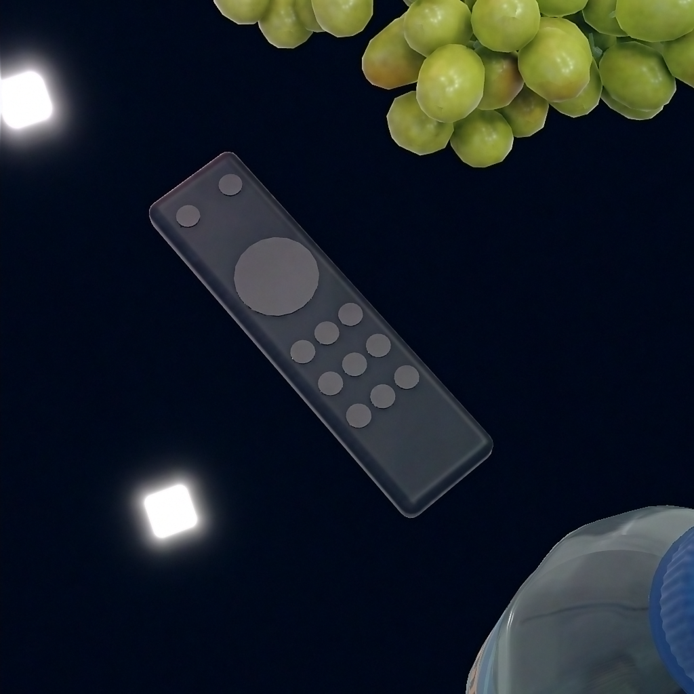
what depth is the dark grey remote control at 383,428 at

Roughly 16.8 inches from the viewpoint.

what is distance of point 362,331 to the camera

The camera is 17.2 inches from point 362,331.

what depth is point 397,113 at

I'd say 17.6 inches.

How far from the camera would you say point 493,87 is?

16.5 inches, roughly.

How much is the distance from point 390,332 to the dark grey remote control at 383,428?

Looks like 1.3 inches.

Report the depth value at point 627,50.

17.1 inches or so.

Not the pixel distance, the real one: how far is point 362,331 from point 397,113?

My estimate is 2.9 inches.

